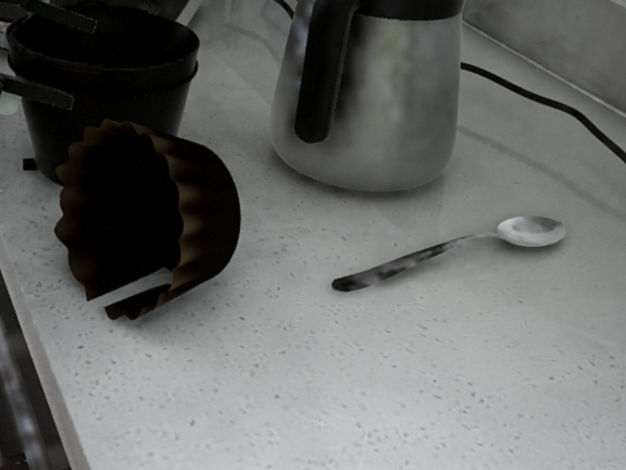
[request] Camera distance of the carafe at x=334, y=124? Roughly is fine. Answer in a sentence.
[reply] The carafe at x=334, y=124 lies at roughly 71 centimetres from the camera.
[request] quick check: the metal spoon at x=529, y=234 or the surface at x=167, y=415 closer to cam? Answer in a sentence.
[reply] Between the metal spoon at x=529, y=234 and the surface at x=167, y=415, the one more in the foreground is the surface at x=167, y=415.
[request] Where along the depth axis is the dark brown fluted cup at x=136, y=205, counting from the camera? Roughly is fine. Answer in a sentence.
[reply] The camera is separated from the dark brown fluted cup at x=136, y=205 by 62 centimetres.
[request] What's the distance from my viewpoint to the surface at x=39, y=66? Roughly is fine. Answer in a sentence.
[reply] In camera coordinates, the surface at x=39, y=66 has a depth of 64 centimetres.
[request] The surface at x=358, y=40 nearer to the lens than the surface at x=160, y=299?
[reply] No
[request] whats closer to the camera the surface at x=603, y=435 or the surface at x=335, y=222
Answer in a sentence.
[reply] Out of the surface at x=603, y=435 and the surface at x=335, y=222, closest to the camera is the surface at x=603, y=435.
